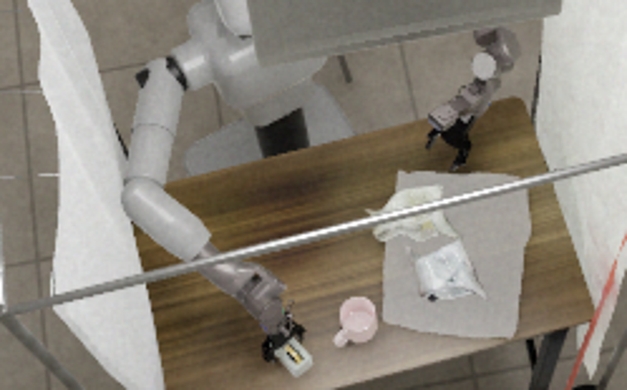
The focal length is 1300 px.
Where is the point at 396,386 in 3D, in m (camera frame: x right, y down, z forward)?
(0.237, 0.545, 3.697)

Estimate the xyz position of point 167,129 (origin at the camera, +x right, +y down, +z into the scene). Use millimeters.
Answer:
(-301, -135, 2709)

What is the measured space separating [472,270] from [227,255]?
1.108 meters

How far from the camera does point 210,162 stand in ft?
12.253

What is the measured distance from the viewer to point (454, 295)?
2961mm

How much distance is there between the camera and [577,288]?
2.991 m

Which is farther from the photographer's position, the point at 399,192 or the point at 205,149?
the point at 205,149

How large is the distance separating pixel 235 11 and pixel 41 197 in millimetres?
1629

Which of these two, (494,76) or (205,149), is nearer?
(494,76)

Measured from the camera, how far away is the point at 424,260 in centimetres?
292.1

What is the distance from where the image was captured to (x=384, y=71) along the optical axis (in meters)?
4.092

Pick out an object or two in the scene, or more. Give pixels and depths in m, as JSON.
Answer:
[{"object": "pink mug", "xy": [356, 330], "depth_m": 2.895}]

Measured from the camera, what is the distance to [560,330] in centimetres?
297.5

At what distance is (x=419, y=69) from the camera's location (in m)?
4.086

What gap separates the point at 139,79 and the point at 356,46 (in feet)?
4.913

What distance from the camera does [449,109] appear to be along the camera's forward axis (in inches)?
107.83

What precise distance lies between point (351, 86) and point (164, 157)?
1483 millimetres
